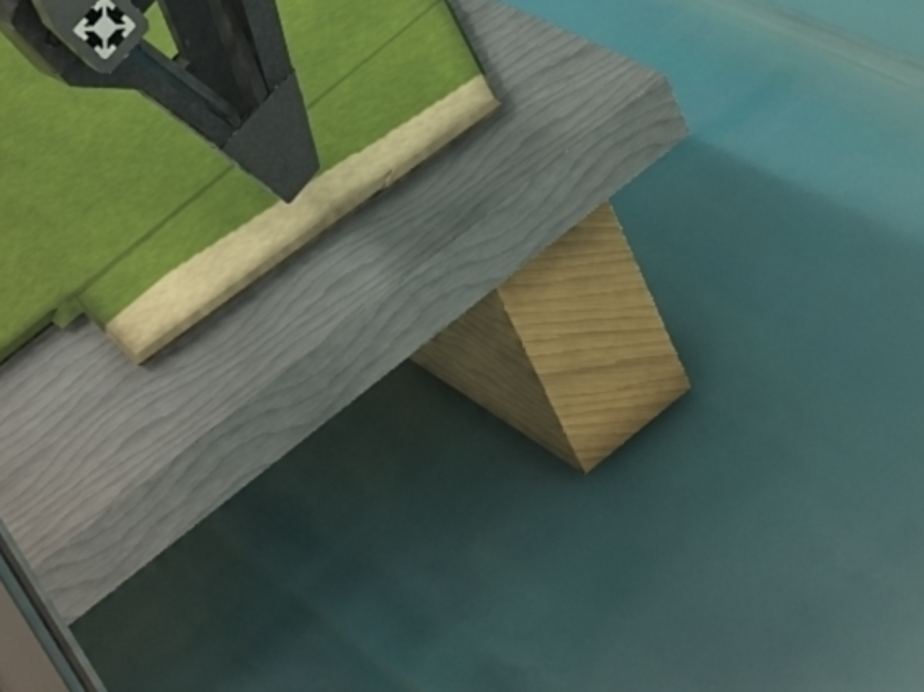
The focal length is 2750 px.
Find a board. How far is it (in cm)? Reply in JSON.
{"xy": [495, 289], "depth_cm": 72.2}
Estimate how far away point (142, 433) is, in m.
0.67
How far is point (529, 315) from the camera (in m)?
0.73
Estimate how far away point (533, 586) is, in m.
0.73
